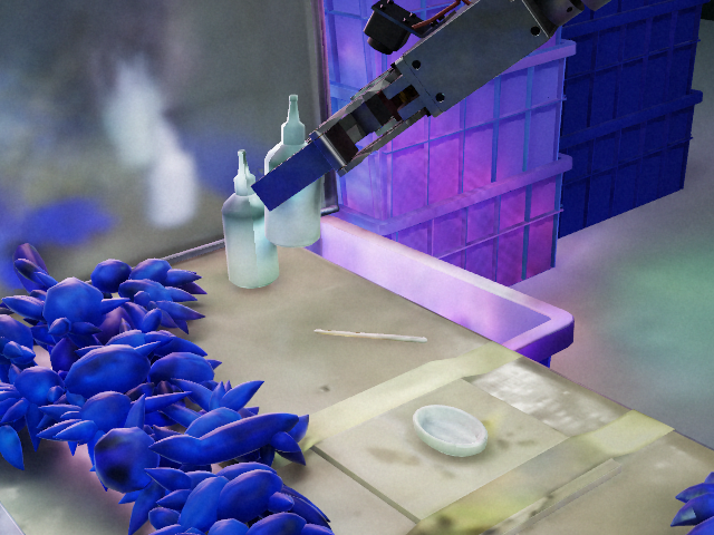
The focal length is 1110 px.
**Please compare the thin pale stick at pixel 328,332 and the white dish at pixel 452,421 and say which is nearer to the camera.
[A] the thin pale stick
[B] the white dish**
[B] the white dish

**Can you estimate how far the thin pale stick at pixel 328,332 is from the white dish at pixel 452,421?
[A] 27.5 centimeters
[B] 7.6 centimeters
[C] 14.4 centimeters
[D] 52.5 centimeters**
[C] 14.4 centimeters

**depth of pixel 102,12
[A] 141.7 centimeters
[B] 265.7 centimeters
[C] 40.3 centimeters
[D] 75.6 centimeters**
[D] 75.6 centimeters

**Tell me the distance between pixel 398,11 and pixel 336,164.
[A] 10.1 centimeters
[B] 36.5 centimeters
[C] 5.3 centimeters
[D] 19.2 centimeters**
[A] 10.1 centimeters

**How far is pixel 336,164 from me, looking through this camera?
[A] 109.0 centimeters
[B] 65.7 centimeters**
[B] 65.7 centimeters

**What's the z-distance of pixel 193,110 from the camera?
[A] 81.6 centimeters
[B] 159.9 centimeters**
[A] 81.6 centimeters

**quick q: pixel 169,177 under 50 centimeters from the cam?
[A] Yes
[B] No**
[B] No

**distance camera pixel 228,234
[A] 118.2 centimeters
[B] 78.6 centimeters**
[B] 78.6 centimeters

